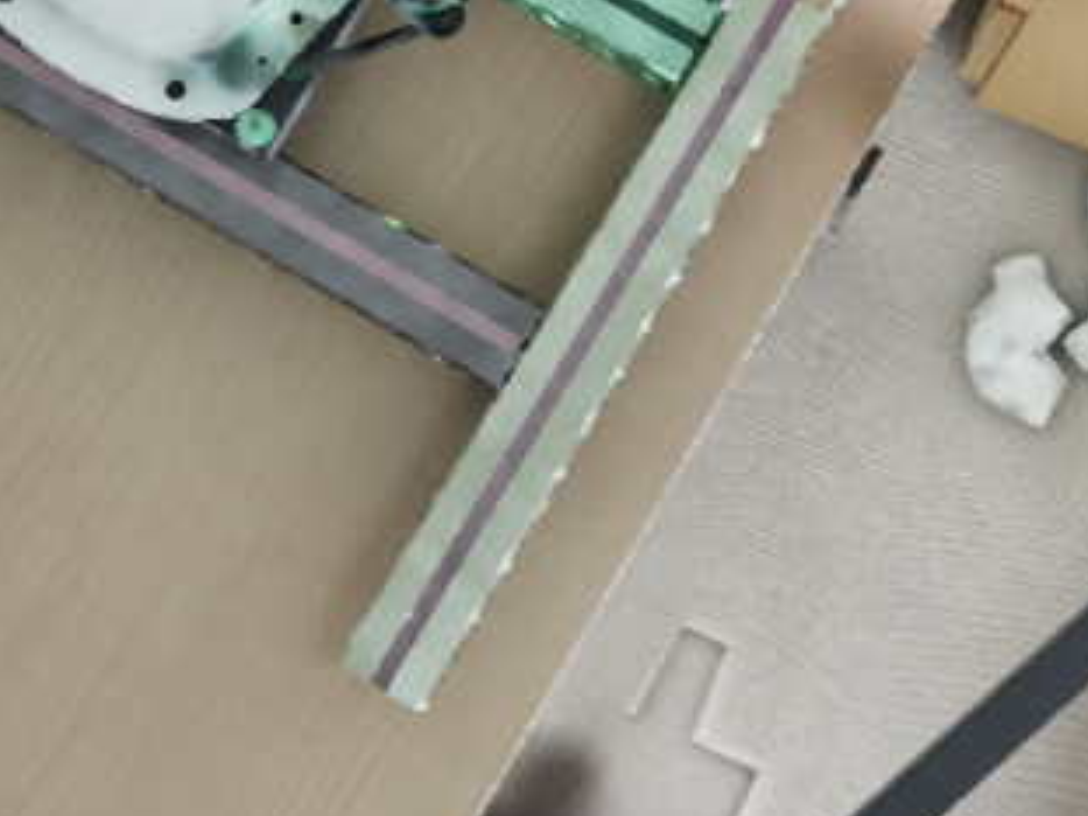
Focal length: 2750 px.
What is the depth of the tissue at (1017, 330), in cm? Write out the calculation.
Actual size ≈ 11.2 cm
Opposite edges: (1009, 412), (1026, 256)
Size in the image = √((1026 - 1009)² + (412 - 256)²) = 157 px
Depth = focal length · actual size / size in the image = 2750 · 11.2 / 157 = 196.2 cm
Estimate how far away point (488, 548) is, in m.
1.124
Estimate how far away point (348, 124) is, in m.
1.179
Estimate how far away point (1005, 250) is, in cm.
198.1
